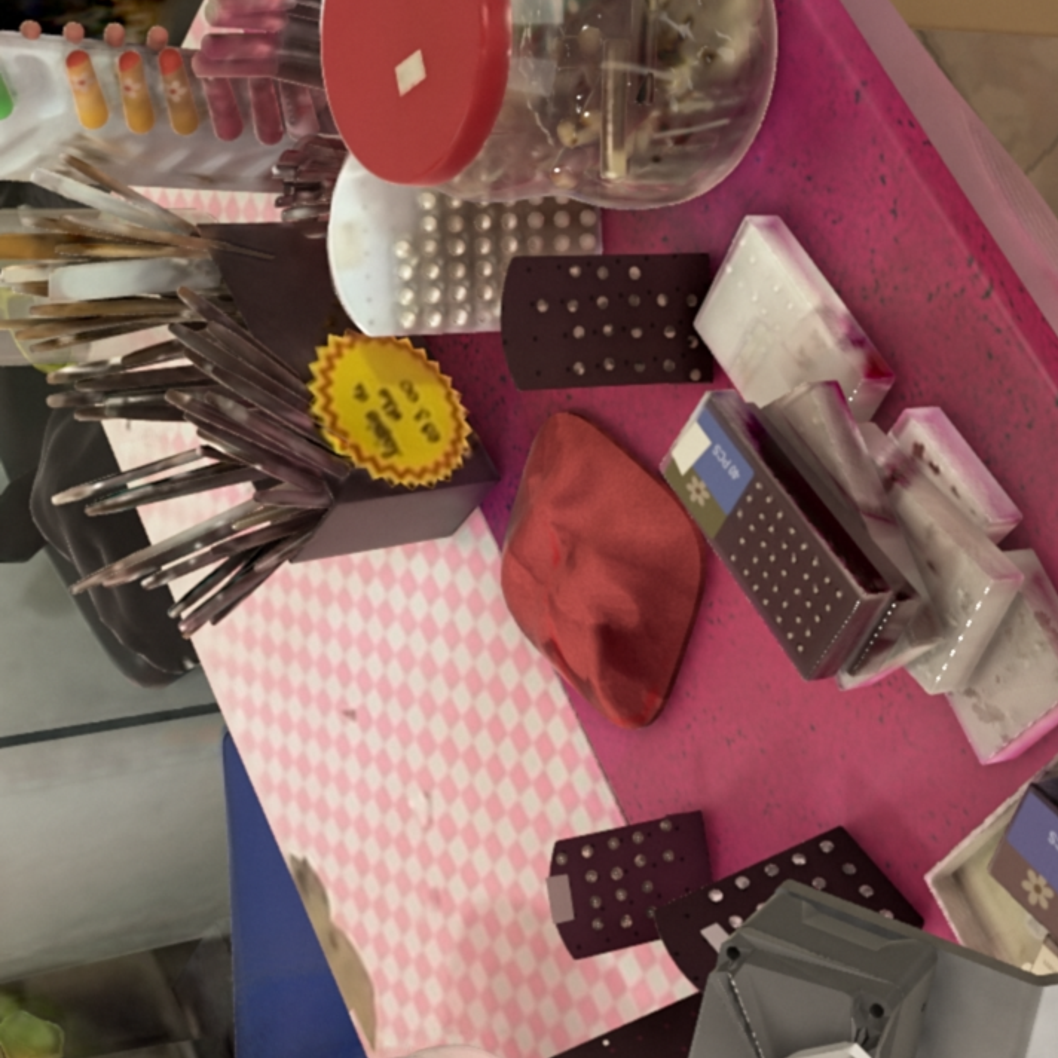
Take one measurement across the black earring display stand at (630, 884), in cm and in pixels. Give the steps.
Physical size ~ 5.3 cm
Opposite edges: (617, 827), (644, 943)
Size in pixels = sqrt((644 - 617)**2 + (943 - 827)**2) = 119 px
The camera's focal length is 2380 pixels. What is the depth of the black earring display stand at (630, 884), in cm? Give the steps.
Depth = focal length * physical size / size in pixels = 2380 * 5.3 / 119 = 106.0 cm
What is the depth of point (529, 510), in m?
1.14
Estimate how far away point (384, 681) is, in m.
1.30
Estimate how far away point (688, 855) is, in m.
1.09
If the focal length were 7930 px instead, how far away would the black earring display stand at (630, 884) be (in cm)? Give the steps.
Depth = focal length * physical size / size in pixels = 7930 * 5.3 / 119 = 353.2 cm
